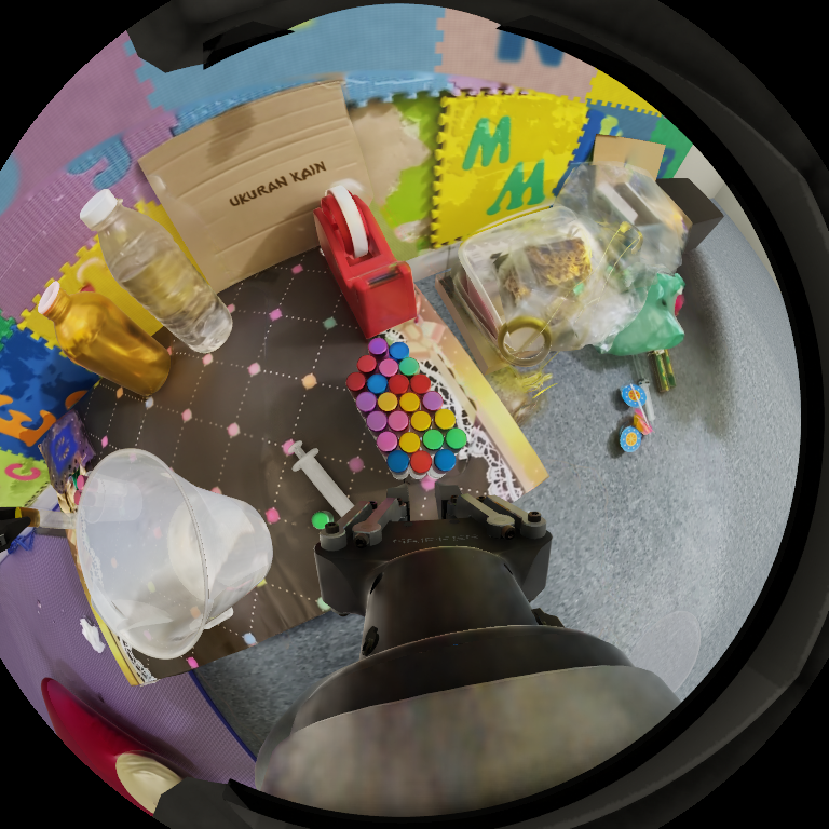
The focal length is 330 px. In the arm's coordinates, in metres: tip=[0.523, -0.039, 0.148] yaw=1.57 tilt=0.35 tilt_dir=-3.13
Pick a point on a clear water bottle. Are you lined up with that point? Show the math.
Clear water bottle: at (193, 309)
Where the gripper would land: (416, 490)
Offset right in the picture: about -0.218 m
Offset up in the picture: about 0.170 m
Picture right, in the arm's axes = (cos(yaw), sin(yaw)) = (cos(1.57), sin(1.57)) = (0.001, 1.000)
Picture up, in the arm's axes = (-sin(yaw), cos(yaw)) = (-1.000, 0.001)
Move = offset right * picture right + offset up * picture up = -0.218 * (0.001, 1.000) + 0.170 * (-1.000, 0.001) = (-0.170, -0.218) m
Target = tip + move = (0.523, -0.039) + (-0.170, -0.218) = (0.353, -0.257) m
Length of the move = sqrt((-0.170)^2 + (-0.218)^2) = 0.276 m
Lined up (within 0.02 m)? 0.276 >= 0.02, so no
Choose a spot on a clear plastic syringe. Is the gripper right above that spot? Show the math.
Clear plastic syringe: at (335, 501)
Where the gripper would land: (416, 490)
Offset right in the picture: about -0.075 m
Offset up in the picture: about -0.009 m
Picture right, in the arm's axes = (cos(yaw), sin(yaw)) = (cos(1.57), sin(1.57)) = (0.001, 1.000)
Picture up, in the arm's axes = (-sin(yaw), cos(yaw)) = (-1.000, 0.001)
Move = offset right * picture right + offset up * picture up = -0.075 * (0.001, 1.000) + (-0.009) * (-1.000, 0.001) = (0.009, -0.075) m
Target = tip + move = (0.523, -0.039) + (0.009, -0.075) = (0.532, -0.114) m
Length of the move = sqrt(0.009^2 + (-0.075)^2) = 0.076 m
Lined up (within 0.02 m)? 0.076 >= 0.02, so no
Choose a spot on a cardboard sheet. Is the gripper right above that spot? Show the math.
Cardboard sheet: at (243, 176)
Where the gripper would land: (416, 490)
Offset right in the picture: about -0.176 m
Offset up in the picture: about 0.312 m
Picture right, in the arm's axes = (cos(yaw), sin(yaw)) = (cos(1.57), sin(1.57)) = (0.001, 1.000)
Picture up, in the arm's axes = (-sin(yaw), cos(yaw)) = (-1.000, 0.001)
Move = offset right * picture right + offset up * picture up = -0.176 * (0.001, 1.000) + 0.312 * (-1.000, 0.001) = (-0.312, -0.176) m
Target = tip + move = (0.523, -0.039) + (-0.312, -0.176) = (0.211, -0.215) m
Length of the move = sqrt((-0.312)^2 + (-0.176)^2) = 0.358 m
Lined up (within 0.02 m)? 0.358 >= 0.02, so no
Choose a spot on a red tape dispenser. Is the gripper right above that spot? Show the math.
Red tape dispenser: at (347, 226)
Where the gripper would land: (416, 490)
Offset right in the picture: about -0.059 m
Offset up in the picture: about 0.243 m
Picture right, in the arm's axes = (cos(yaw), sin(yaw)) = (cos(1.57), sin(1.57)) = (0.001, 1.000)
Picture up, in the arm's axes = (-sin(yaw), cos(yaw)) = (-1.000, 0.001)
Move = offset right * picture right + offset up * picture up = -0.059 * (0.001, 1.000) + 0.243 * (-1.000, 0.001) = (-0.243, -0.059) m
Target = tip + move = (0.523, -0.039) + (-0.243, -0.059) = (0.280, -0.098) m
Length of the move = sqrt((-0.243)^2 + (-0.059)^2) = 0.250 m
Lined up (within 0.02 m)? 0.250 >= 0.02, so no
